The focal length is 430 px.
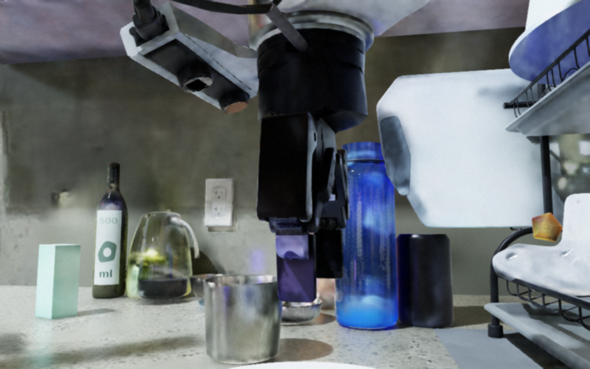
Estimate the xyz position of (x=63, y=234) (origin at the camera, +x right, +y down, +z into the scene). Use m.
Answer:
(-0.587, 0.126, 1.088)

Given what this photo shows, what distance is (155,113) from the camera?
42.69 inches

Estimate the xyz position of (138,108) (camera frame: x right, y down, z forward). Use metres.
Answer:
(-0.399, -0.195, 1.094)

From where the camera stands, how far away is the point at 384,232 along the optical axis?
24.00 inches

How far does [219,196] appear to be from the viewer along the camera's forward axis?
1.020 metres

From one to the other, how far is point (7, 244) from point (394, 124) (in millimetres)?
1043

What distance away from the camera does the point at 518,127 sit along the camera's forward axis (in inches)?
21.14

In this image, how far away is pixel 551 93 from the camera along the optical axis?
1.336 ft

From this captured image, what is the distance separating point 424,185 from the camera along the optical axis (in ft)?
1.990

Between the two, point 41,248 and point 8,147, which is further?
point 8,147

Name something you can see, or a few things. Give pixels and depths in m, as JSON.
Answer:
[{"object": "glass kettle", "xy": [159, 251], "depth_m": 0.883}, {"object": "green box", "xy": [57, 281], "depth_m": 0.682}, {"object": "black dish rack", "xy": [554, 320], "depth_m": 0.493}, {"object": "small steel cup", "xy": [239, 334], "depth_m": 0.443}, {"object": "glass bottle", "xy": [113, 240], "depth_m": 0.884}]

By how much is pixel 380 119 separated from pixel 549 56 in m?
0.220

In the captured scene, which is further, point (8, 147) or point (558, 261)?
point (8, 147)

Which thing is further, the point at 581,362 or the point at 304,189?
the point at 581,362

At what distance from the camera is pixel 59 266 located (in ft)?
2.245

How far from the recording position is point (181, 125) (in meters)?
1.070

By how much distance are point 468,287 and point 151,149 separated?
2.659 ft

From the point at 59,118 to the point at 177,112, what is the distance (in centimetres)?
32.9
